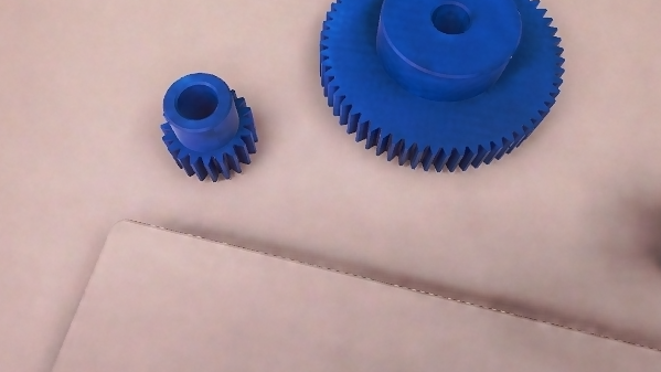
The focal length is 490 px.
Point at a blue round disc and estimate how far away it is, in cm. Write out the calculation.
Location: (451, 40)
Endpoints: (320, 62), (563, 62)
Size in pixels = 563 − 320 = 243 px
Actual size ≈ 6.2 cm
Distance from the camera = focal length × actual size / size in pixels = 490 × 6.2 / 243 = 12.5 cm
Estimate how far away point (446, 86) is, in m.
0.115
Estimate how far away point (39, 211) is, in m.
0.121
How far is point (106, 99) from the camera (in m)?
0.133
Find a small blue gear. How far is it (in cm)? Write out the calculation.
Location: (208, 113)
Endpoints: (181, 78), (231, 168)
Size in pixels = √((231 − 181)² + (168 − 78)²) = 103 px
Actual size ≈ 2.5 cm
Distance from the camera = focal length × actual size / size in pixels = 490 × 2.5 / 103 = 11.9 cm
